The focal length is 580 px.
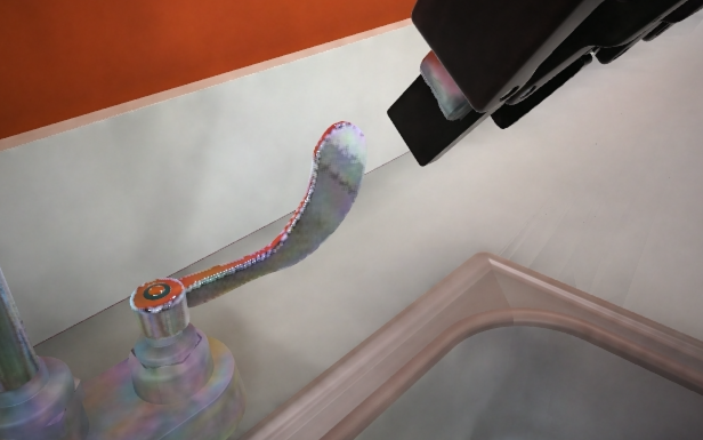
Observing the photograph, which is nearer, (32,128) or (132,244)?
(32,128)

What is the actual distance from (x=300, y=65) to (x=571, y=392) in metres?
0.246

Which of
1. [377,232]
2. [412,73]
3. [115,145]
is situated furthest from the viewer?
[412,73]

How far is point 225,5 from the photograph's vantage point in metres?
0.327

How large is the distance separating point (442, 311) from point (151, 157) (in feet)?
0.570

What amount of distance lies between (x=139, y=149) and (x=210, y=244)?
0.260ft

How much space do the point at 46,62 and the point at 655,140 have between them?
17.61 inches

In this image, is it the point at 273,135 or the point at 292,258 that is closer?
the point at 292,258

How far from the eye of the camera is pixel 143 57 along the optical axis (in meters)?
0.302

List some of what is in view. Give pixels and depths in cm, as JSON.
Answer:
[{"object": "faucet handle", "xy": [328, 197], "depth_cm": 25.1}]

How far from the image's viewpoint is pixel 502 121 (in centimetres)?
20.1

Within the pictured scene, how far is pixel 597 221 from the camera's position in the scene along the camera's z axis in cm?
37.7

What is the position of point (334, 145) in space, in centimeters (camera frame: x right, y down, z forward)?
(-0.7, -3.1, 24.3)

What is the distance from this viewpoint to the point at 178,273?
0.345 metres

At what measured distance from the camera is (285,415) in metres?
0.248

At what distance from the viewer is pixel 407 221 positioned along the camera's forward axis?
1.266 ft

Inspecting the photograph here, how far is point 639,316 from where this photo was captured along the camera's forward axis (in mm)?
294

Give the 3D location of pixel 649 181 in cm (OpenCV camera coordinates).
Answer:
(21.6, -2.8, 42.1)
